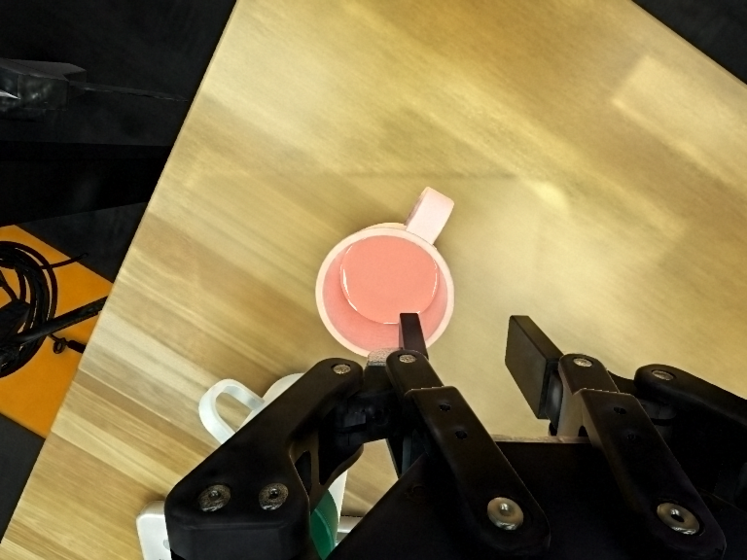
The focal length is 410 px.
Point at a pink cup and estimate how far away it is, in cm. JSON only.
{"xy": [390, 276], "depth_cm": 21.7}
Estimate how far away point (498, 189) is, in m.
0.232
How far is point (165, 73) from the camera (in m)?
0.924
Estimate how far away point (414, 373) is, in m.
0.107
